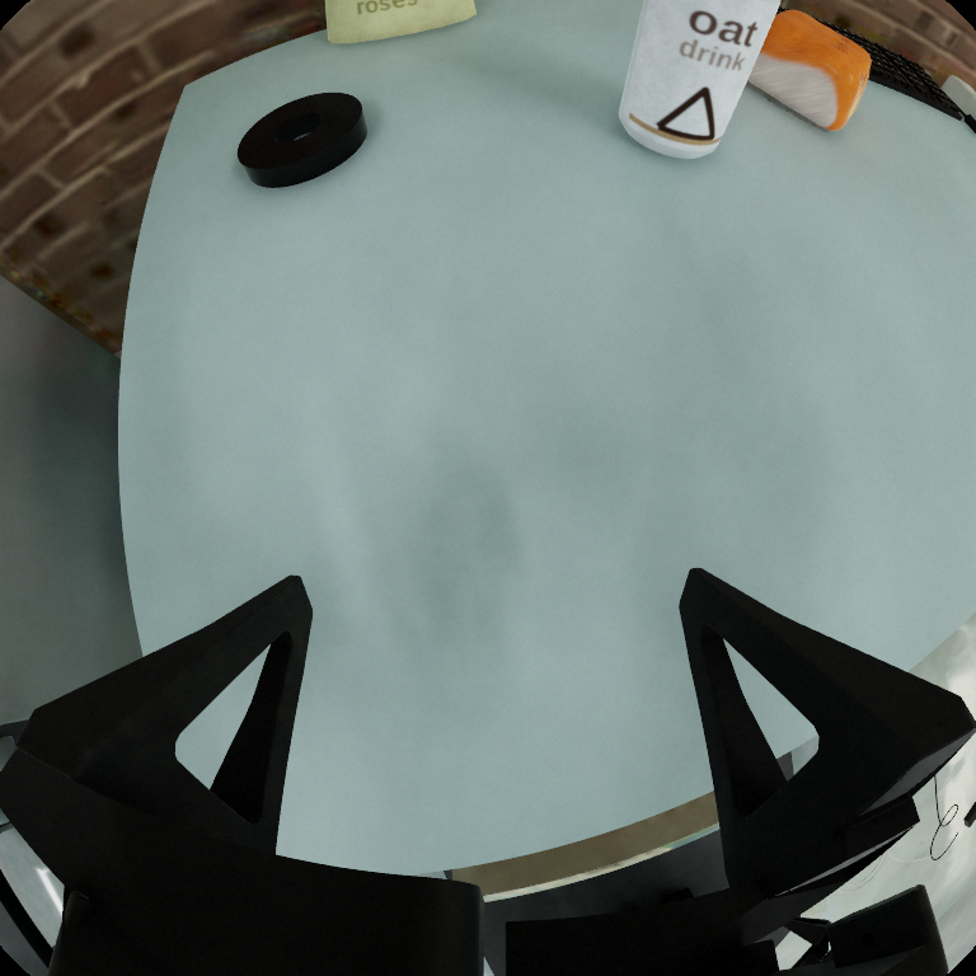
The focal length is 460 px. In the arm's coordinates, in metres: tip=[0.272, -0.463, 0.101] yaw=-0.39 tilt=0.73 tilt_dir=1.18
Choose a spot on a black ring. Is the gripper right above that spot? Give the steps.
Black ring: at (282, 156)
Spot straight below the gripper: (495, 588)
Error right in the image ≈ -0.116 m
Error up in the image ≈ 0.226 m
Image right, in the arm's axes = (cos(yaw), sin(yaw)) = (cos(-0.39), sin(-0.39)) = (0.925, -0.380)
Image up, in the arm's axes = (-sin(yaw), cos(yaw)) = (0.380, 0.925)
Move = error right × image right + error up × image up = -0.116 × (0.925, -0.380) + 0.226 × (0.380, 0.925) = (-0.021, 0.253) m
Target = tip + move = (0.272, -0.463) + (-0.021, 0.253) = (0.251, -0.210) m
Length of the move = √((-0.021)² + 0.253²) = 0.254 m
Lined up (within 0.02 m)? 0.254 ≥ 0.02, so no
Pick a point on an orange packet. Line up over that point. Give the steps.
Orange packet: at (787, 61)
Spot straight below the gripper: (495, 588)
Error right in the image ≈ 0.233 m
Error up in the image ≈ 0.361 m
Image right, in the arm's axes = (cos(yaw), sin(yaw)) = (cos(-0.39), sin(-0.39)) = (0.925, -0.380)
Image up, in the arm's axes = (-sin(yaw), cos(yaw)) = (0.380, 0.925)
Move = error right × image right + error up × image up = 0.233 × (0.925, -0.380) + 0.361 × (0.380, 0.925) = (0.353, 0.245) m
Target = tip + move = (0.272, -0.463) + (0.353, 0.245) = (0.625, -0.218) m
Length of the move = √(0.353² + 0.245²) = 0.430 m
Already lined up (within 0.02 m)? 0.430 ≥ 0.02, so no
